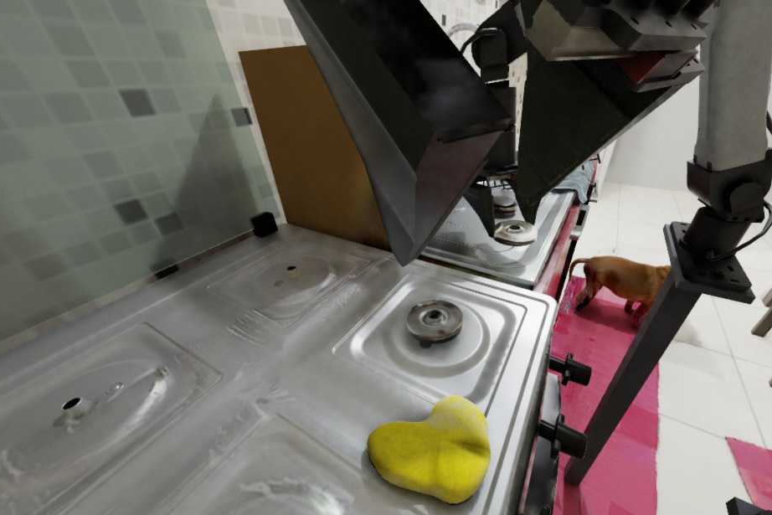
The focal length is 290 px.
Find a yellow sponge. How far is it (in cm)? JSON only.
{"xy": [452, 435], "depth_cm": 23.7}
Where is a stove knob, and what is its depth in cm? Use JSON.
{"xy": [558, 438], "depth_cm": 27.7}
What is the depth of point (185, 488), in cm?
22.6
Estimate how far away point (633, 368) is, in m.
0.61
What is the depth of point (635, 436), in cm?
103.6
